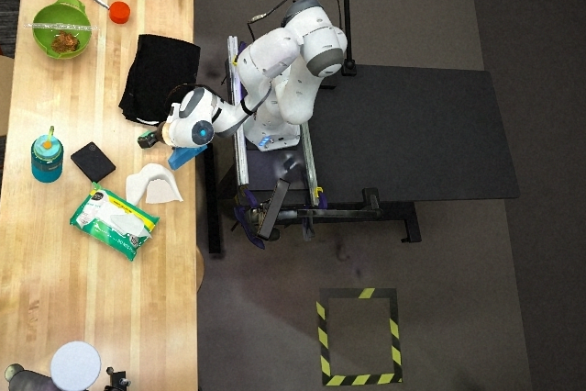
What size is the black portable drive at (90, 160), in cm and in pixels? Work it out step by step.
Physical size ≈ 12.0 cm
Edges: (80, 148), (105, 176)
Apparent size = √((105 - 80)² + (176 - 148)²) = 38 px
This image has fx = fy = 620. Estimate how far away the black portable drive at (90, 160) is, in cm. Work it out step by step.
Distance from the camera = focal length · physical size / apparent size = 620 · 12.0 / 38 = 195.8 cm
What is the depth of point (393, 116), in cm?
250.3
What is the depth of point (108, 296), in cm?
187.2
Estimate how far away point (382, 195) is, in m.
2.360
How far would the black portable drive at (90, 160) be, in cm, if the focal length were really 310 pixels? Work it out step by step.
Distance from the camera = focal length · physical size / apparent size = 310 · 12.0 / 38 = 97.9 cm
